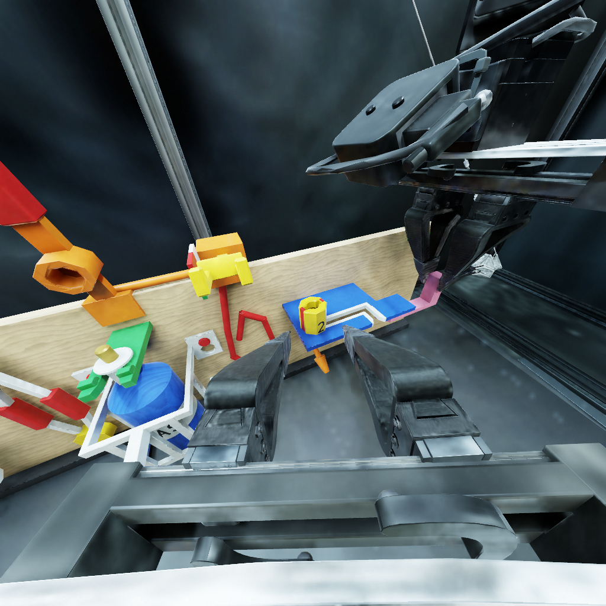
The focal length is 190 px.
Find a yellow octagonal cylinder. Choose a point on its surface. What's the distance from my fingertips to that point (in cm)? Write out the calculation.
Where the fingertips would meet: at (316, 332), depth ~ 14.7 cm
Yellow octagonal cylinder: at (318, 318), depth ~ 16.6 cm
Forward = object depth - fingertip depth = 16.6 - 14.7 = 1.9 cm
Right of the fingertips ~ 0.3 cm
Down from the fingertips ~ -0.8 cm
Total distance = sqrt(forward**2 + right**2 + down**2) = sqrt(1.9**2 + 0.3**2 + (-0.8)**2) = 2.1 cm
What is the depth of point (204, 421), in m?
0.07
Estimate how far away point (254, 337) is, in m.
0.23
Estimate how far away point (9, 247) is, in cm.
23.2
